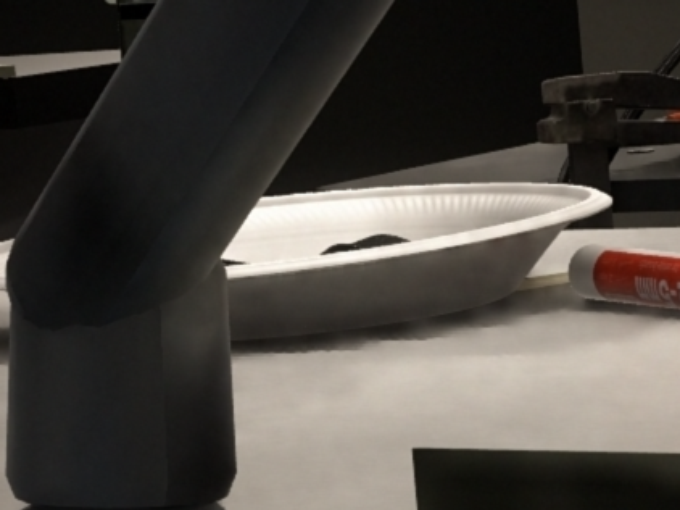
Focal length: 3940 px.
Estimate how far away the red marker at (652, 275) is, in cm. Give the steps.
Physical size ~ 1.7 cm
Opposite edges: (649, 304), (655, 250)
Size in the image = sqrt((655 - 649)**2 + (304 - 250)**2) = 54 px
Distance from the camera = focal length * physical size / size in the image = 3940 * 1.7 / 54 = 124.0 cm
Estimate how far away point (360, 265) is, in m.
1.23
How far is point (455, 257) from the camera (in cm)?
125.3
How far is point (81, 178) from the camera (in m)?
0.67
